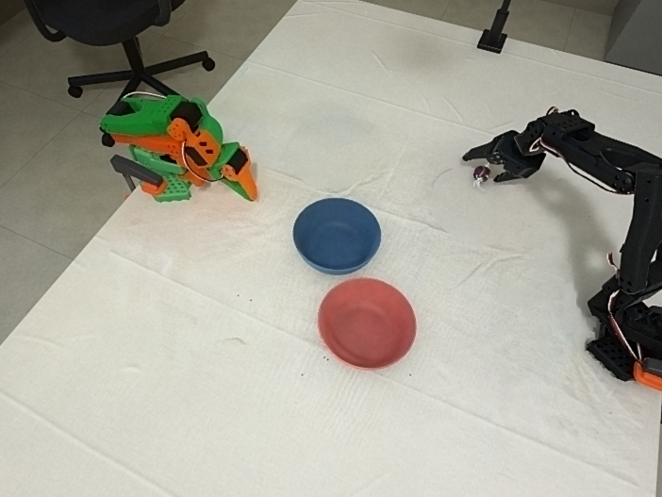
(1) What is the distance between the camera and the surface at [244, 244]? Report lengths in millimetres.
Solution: About 693 mm.
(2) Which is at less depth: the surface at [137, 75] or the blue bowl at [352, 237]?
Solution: The blue bowl at [352, 237].
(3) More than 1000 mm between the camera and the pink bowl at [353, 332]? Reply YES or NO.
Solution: NO.
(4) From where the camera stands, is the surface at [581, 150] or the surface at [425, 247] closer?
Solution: The surface at [581, 150].
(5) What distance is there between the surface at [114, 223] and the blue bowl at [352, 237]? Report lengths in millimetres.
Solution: About 376 mm.
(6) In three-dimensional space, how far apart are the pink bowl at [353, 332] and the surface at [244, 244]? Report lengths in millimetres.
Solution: About 214 mm.
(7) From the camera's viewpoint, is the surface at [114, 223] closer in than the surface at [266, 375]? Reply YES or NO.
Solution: NO.
